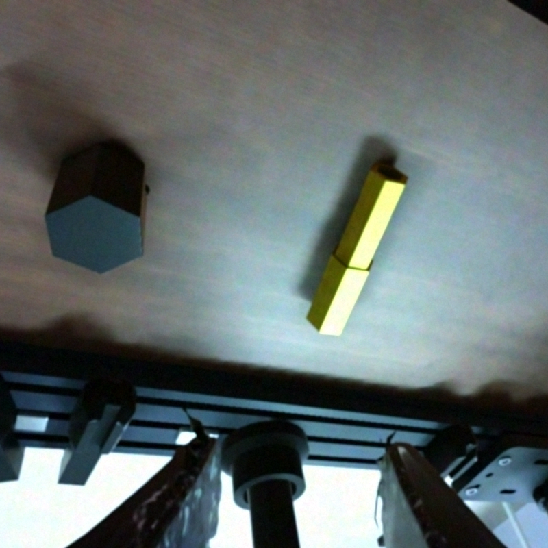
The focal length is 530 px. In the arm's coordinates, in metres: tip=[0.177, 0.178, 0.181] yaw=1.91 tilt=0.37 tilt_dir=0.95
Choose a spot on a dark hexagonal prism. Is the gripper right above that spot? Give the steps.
Dark hexagonal prism: at (95, 204)
Going straight down, the gripper lands at: (236, 114)
Gap right in the image ≈ -0.050 m
Gap up in the image ≈ -0.011 m
Image right, in the arm's axes = (cos(yaw), sin(yaw)) = (cos(1.91), sin(1.91)) = (-0.333, 0.943)
Image up, in the arm's axes = (-sin(yaw), cos(yaw)) = (-0.943, -0.333)
Move = gap right × image right + gap up × image up = -0.050 × (-0.333, 0.943) + (-0.011) × (-0.943, -0.333) = (0.027, -0.043) m
Target = tip + move = (0.177, 0.178) + (0.027, -0.043) = (0.204, 0.135) m
Length of the move = √(0.027² + (-0.043)²) = 0.051 m
Lined up (within 0.02 m)? 0.051 ≥ 0.02, so no
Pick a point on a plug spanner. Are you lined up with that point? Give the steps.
Plug spanner: at (331, 299)
Going straight down, the gripper lands at: (236, 114)
Gap right in the image ≈ 0.036 m
Gap up in the image ≈ -0.086 m
Image right, in the arm's axes = (cos(yaw), sin(yaw)) = (cos(1.91), sin(1.91)) = (-0.333, 0.943)
Image up, in the arm's axes = (-sin(yaw), cos(yaw)) = (-0.943, -0.333)
Move = gap right × image right + gap up × image up = 0.036 × (-0.333, 0.943) + (-0.086) × (-0.943, -0.333) = (0.069, 0.063) m
Target = tip + move = (0.177, 0.178) + (0.069, 0.063) = (0.246, 0.241) m
Length of the move = √(0.069² + 0.063²) = 0.093 m
Lined up (within 0.02 m)? 0.093 ≥ 0.02, so no
